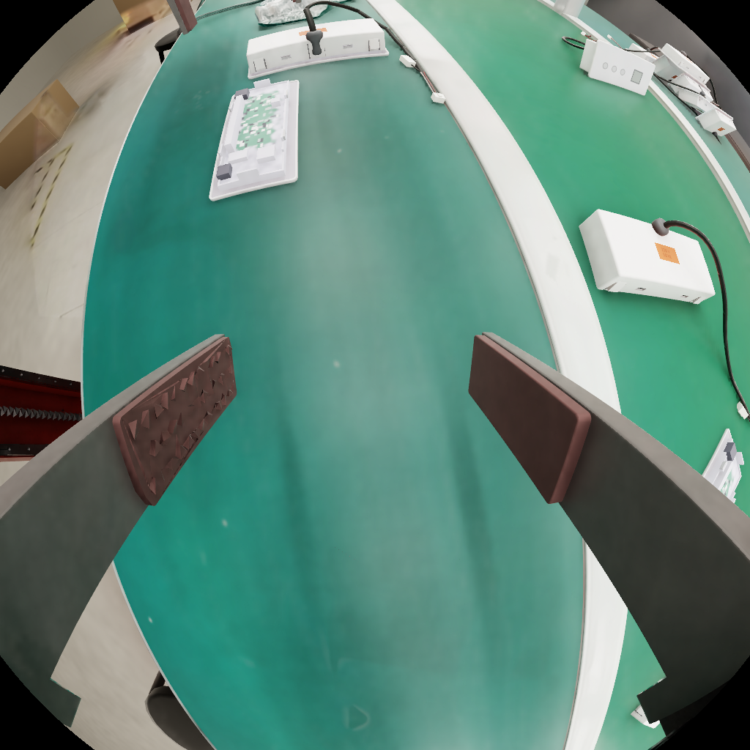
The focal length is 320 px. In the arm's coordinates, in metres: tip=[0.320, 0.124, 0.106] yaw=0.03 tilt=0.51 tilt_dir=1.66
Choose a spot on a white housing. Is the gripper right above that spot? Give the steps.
White housing: pixel (615, 261)
Going straight down, the gripper lands at: (360, 387)
Error right in the image ≈ 0.155 m
Error up in the image ≈ 0.069 m
Image right, in the arm's axes = (cos(yaw), sin(yaw)) = (cos(0.03), sin(0.03)) = (1.000, 0.030)
Image up, in the arm's axes = (-sin(yaw), cos(yaw)) = (-0.030, 1.000)
Move = error right × image right + error up × image up = 0.155 × (1.000, 0.030) + 0.069 × (-0.030, 1.000) = (0.153, 0.074) m
Target = tip + move = (0.320, 0.124) + (0.153, 0.074) = (0.473, 0.198) m
Length of the move = √(0.153² + 0.074²) = 0.170 m
Lined up (within 0.02 m)? 0.170 ≥ 0.02, so no
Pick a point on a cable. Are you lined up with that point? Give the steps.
Cable: pixel (684, 225)
Going straight down, the gripper lands at: (360, 387)
Error right in the image ≈ 0.223 m
Error up in the image ≈ 0.099 m
Image right, in the arm's axes = (cos(yaw), sin(yaw)) = (cos(0.03), sin(0.03)) = (1.000, 0.030)
Image up, in the arm's axes = (-sin(yaw), cos(yaw)) = (-0.030, 1.000)
Move = error right × image right + error up × image up = 0.223 × (1.000, 0.030) + 0.099 × (-0.030, 1.000) = (0.220, 0.106) m
Target = tip + move = (0.320, 0.124) + (0.220, 0.106) = (0.540, 0.230) m
Length of the move = √(0.220² + 0.106²) = 0.244 m
Lined up (within 0.02 m)? 0.244 ≥ 0.02, so no
